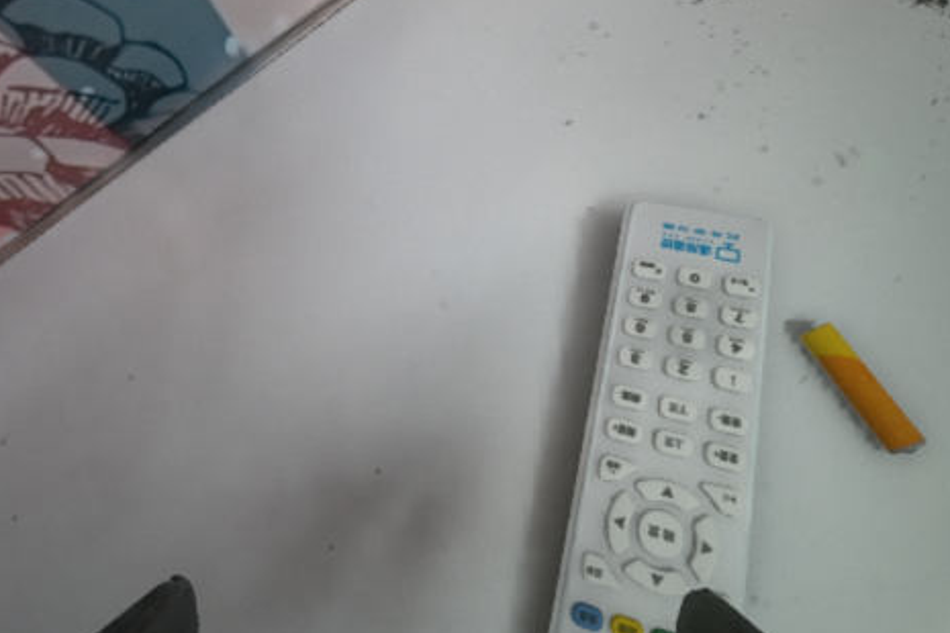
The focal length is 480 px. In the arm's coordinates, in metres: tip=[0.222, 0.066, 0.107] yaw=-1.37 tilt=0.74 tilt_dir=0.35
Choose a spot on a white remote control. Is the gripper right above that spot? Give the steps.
White remote control: pixel (689, 433)
Where the gripper would land: (466, 556)
Error right in the image ≈ 0.070 m
Error up in the image ≈ 0.039 m
Image right, in the arm's axes = (cos(yaw), sin(yaw)) = (cos(-1.37), sin(-1.37)) = (0.199, -0.980)
Image up, in the arm's axes = (-sin(yaw), cos(yaw)) = (0.980, 0.199)
Move = error right × image right + error up × image up = 0.070 × (0.199, -0.980) + 0.039 × (0.980, 0.199) = (0.052, -0.061) m
New position = tip + move = (0.222, 0.066) + (0.052, -0.061) = (0.274, 0.005) m
Length of the move = √(0.052² + (-0.061)²) = 0.080 m
Lined up (within 0.02 m)? 0.080 ≥ 0.02, so no
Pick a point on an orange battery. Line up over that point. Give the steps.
Orange battery: pixel (891, 423)
Where the gripper would land: (466, 556)
Error right in the image ≈ 0.133 m
Error up in the image ≈ 0.043 m
Image right, in the arm's axes = (cos(yaw), sin(yaw)) = (cos(-1.37), sin(-1.37)) = (0.199, -0.980)
Image up, in the arm's axes = (-sin(yaw), cos(yaw)) = (0.980, 0.199)
Move = error right × image right + error up × image up = 0.133 × (0.199, -0.980) + 0.043 × (0.980, 0.199) = (0.069, -0.122) m
New position = tip + move = (0.222, 0.066) + (0.069, -0.122) = (0.291, -0.056) m
Length of the move = √(0.069² + (-0.122)²) = 0.140 m
Lined up to begin with (within 0.02 m)? 0.140 ≥ 0.02, so no
